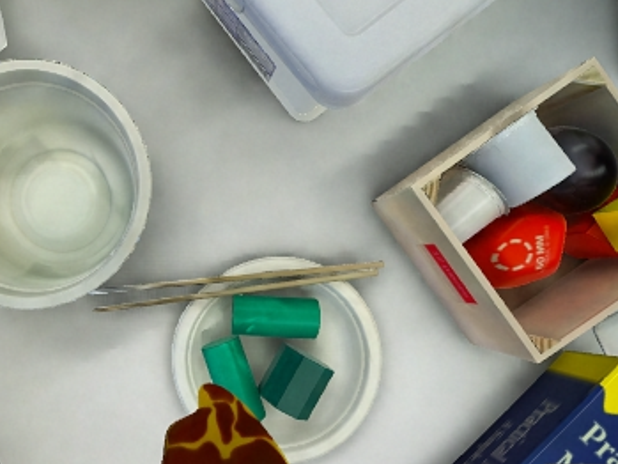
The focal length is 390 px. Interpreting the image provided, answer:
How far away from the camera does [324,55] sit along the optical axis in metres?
0.19

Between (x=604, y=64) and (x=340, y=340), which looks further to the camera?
(x=604, y=64)

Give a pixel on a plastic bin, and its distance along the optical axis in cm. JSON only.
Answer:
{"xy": [296, 91], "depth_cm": 25.6}

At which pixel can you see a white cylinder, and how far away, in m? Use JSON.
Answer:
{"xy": [521, 144], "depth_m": 0.274}

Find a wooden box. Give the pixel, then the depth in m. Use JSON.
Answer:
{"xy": [537, 307], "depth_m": 0.323}

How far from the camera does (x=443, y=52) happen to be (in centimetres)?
34.5

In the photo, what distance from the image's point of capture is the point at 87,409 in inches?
9.99

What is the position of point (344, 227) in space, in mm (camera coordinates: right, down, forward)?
(20, -1, 315)

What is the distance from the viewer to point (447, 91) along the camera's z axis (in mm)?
343

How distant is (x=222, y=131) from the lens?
11.79 inches

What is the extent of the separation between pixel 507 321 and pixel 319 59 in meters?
0.19

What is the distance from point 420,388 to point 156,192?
0.25 metres

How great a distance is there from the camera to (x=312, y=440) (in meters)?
0.28

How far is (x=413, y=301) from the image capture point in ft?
1.06

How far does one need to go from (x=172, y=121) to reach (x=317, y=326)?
0.19m

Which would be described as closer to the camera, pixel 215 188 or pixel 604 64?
pixel 215 188

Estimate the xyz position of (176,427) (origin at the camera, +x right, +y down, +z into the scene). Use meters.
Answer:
(-0.058, 0.085, 0.151)

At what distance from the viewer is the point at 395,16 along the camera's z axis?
202mm

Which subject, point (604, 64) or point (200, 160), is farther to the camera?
point (604, 64)

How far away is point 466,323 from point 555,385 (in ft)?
0.25
